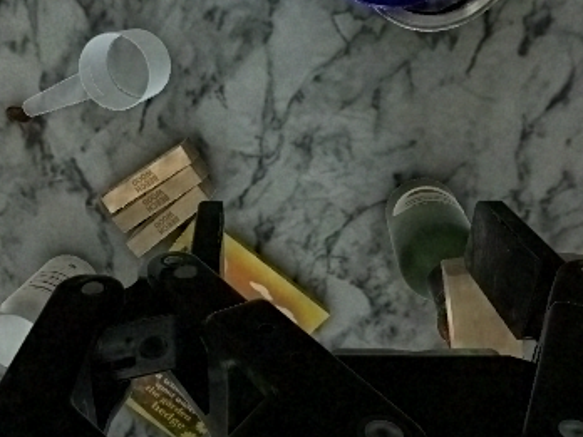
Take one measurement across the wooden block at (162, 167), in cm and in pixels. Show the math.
True size: about 7.8 cm
Edges: (105, 205), (194, 147)
Size in the image = sqrt((194 - 105)^2 + (205 - 147)^2) = 106 px
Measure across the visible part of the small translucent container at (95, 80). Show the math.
True size: about 4.1 cm
Edges: (90, 38), (99, 105)
Size in the image = sqrt((99 - 90)^2 + (105 - 38)^2) = 68 px
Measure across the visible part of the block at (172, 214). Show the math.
True size: about 7.9 cm
Edges: (130, 248), (212, 183)
Size in the image = sqrt((212 - 130)^2 + (248 - 183)^2) = 105 px
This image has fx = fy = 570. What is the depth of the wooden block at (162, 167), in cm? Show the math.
Distance from the camera = focal length * true size / size in the image = 570 * 7.8 / 106 = 41.9 cm
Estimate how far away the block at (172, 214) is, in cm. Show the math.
Distance from the camera = focal length * true size / size in the image = 570 * 7.9 / 105 = 42.9 cm
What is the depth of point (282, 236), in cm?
43.2
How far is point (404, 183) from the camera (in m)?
0.396
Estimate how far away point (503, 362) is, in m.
0.096
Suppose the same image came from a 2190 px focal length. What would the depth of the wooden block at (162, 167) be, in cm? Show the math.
Distance from the camera = focal length * true size / size in the image = 2190 * 7.8 / 106 = 161.2 cm
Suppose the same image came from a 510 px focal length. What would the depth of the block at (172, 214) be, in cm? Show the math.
Distance from the camera = focal length * true size / size in the image = 510 * 7.9 / 105 = 38.4 cm
